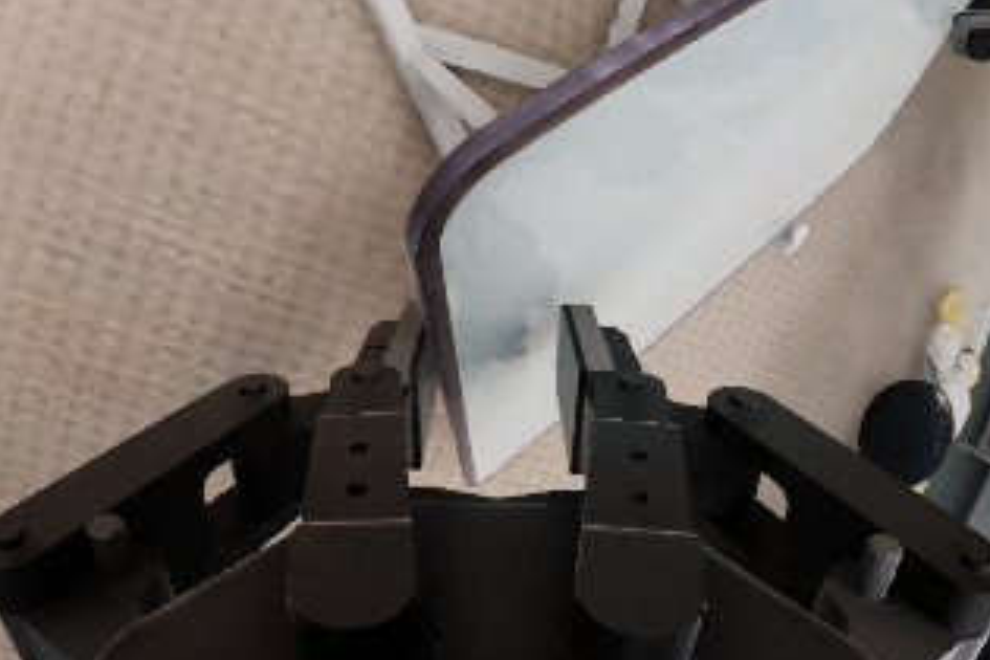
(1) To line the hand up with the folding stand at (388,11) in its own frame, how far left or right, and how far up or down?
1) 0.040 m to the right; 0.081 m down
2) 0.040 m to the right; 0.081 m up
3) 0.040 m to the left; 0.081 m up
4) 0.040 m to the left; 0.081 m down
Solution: 3) 0.040 m to the left; 0.081 m up
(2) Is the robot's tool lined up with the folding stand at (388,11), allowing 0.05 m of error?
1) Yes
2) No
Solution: 2) No
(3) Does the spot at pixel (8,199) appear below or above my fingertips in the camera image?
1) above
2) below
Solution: 1) above
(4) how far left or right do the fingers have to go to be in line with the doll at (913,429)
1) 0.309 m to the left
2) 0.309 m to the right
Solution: 2) 0.309 m to the right
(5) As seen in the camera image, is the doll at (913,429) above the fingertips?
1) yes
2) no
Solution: 2) no
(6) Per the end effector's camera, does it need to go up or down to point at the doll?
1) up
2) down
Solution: 2) down
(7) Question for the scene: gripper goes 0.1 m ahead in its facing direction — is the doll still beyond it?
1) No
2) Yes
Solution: 2) Yes
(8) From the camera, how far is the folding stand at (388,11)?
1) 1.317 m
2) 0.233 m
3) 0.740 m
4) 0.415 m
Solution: 2) 0.233 m
